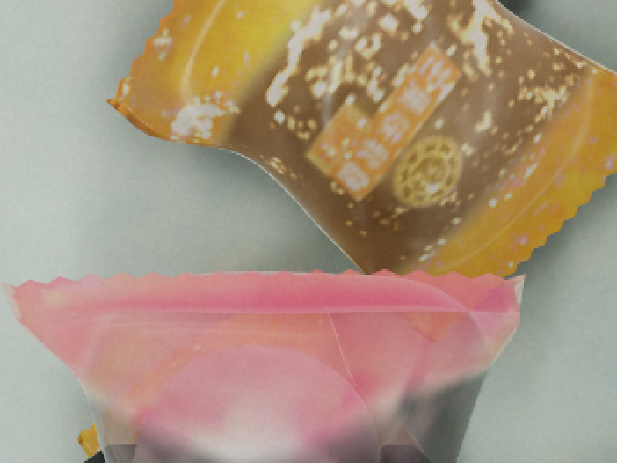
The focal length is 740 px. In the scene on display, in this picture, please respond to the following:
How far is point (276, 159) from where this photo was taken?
11.5cm

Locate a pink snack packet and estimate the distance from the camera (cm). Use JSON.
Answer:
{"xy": [292, 451], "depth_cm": 7.1}

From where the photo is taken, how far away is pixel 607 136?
0.394 feet

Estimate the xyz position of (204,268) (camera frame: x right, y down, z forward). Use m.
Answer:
(-0.020, 0.007, 0.142)

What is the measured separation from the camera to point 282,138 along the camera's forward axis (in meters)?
0.111

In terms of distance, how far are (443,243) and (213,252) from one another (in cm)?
4.5

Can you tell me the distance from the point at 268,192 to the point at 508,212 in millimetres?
44

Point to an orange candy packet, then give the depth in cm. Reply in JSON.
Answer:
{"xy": [327, 71], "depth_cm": 10.4}

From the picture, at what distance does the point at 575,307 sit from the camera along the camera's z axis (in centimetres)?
14.1

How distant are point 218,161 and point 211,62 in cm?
2.6

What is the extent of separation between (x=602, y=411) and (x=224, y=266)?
8.1 cm

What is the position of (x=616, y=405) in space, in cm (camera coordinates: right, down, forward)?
(6.2, 3.5, 14.6)

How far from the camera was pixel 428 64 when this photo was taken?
0.105 metres

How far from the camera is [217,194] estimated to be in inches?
5.45

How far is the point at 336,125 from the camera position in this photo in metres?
0.106

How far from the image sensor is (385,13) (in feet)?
0.339
